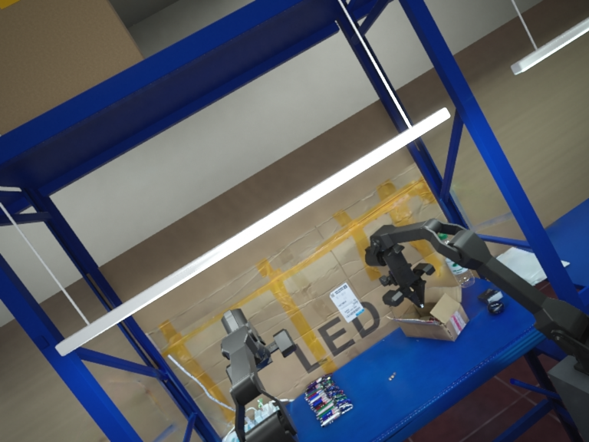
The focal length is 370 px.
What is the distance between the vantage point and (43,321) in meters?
0.816

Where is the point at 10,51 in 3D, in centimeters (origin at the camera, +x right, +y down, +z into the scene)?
(-61.3, -36.5, 79.2)

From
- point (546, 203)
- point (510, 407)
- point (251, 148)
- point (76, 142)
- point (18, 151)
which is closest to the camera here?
point (18, 151)

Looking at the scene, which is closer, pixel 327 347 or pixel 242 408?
pixel 242 408

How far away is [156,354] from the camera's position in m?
1.224

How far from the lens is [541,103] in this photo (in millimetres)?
1389

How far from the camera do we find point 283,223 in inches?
50.20

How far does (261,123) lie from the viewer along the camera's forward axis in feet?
8.773

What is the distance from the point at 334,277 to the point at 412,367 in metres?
0.378

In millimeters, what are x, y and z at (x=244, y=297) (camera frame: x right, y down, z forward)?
(-173, 263, 1264)

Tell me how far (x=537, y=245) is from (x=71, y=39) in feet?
4.082

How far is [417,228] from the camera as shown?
0.941m

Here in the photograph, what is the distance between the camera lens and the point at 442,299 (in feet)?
3.823

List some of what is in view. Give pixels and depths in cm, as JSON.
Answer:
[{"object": "open cardboard box", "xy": [439, 308], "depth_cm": 113.9}]

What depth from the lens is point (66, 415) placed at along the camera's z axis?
1.239m

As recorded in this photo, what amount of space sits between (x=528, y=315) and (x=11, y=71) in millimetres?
1426

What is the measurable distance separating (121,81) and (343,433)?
105.8cm

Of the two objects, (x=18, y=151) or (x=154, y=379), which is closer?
(x=18, y=151)
